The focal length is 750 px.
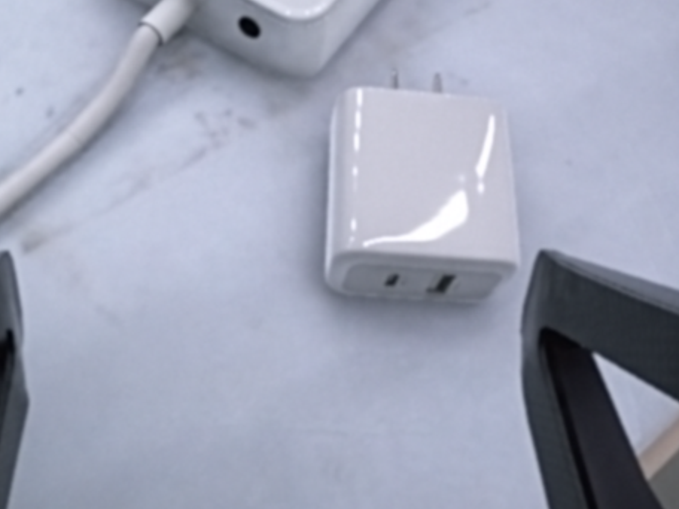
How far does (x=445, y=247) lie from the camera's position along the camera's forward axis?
17.6cm

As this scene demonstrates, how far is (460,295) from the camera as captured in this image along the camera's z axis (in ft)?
0.638

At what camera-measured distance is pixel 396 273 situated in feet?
0.596

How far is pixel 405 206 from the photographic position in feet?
0.588

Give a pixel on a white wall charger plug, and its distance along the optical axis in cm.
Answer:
(423, 148), 18.6 cm

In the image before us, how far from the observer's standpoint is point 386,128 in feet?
0.615

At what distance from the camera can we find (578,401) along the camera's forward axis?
0.321ft

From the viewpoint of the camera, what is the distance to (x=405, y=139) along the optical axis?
18.7 centimetres

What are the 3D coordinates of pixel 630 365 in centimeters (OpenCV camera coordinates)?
(3.3, 1.3, 8.0)

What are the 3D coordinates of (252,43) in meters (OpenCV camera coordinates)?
(-0.025, -0.063, 0.215)

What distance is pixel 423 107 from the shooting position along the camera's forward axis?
191 millimetres
